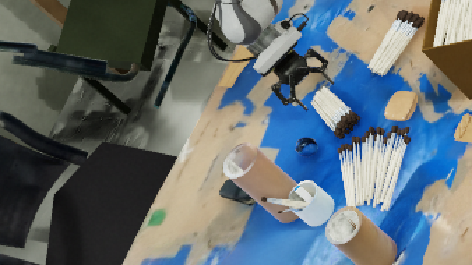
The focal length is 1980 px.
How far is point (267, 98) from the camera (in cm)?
502.2
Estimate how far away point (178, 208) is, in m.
4.969
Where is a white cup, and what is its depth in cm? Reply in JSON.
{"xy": [320, 215], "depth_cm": 464.3}
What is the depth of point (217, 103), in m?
5.116
